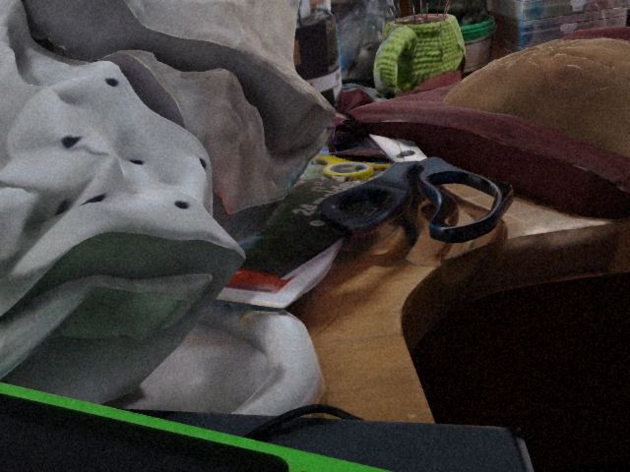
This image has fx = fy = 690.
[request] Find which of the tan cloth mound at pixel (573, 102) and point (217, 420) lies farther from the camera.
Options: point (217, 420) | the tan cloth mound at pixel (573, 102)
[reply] the tan cloth mound at pixel (573, 102)
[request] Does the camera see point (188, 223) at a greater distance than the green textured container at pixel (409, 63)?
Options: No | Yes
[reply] No
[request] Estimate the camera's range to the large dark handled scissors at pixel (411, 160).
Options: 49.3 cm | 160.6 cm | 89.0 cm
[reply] 49.3 cm
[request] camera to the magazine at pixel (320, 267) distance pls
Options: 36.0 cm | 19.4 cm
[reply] 36.0 cm
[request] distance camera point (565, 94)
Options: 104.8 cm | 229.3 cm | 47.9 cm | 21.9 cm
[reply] 47.9 cm
